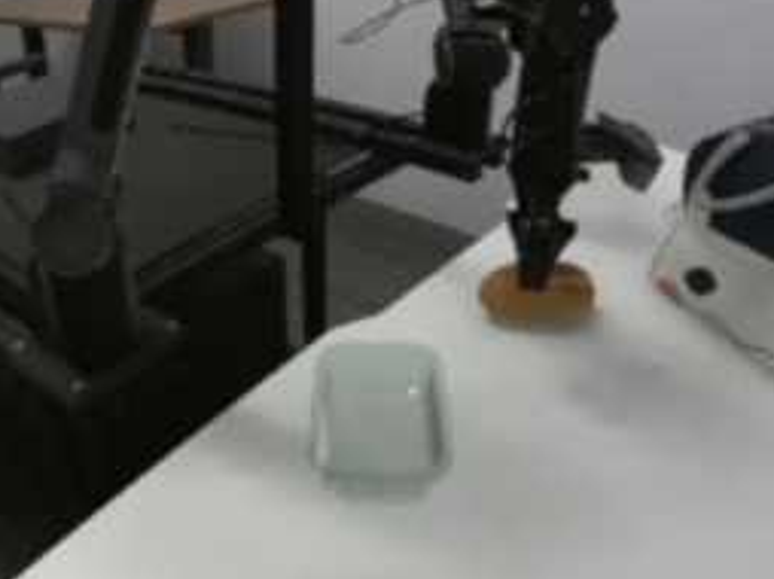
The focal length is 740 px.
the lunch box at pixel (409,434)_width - 9.8 centimetres
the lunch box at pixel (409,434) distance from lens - 56.6 centimetres
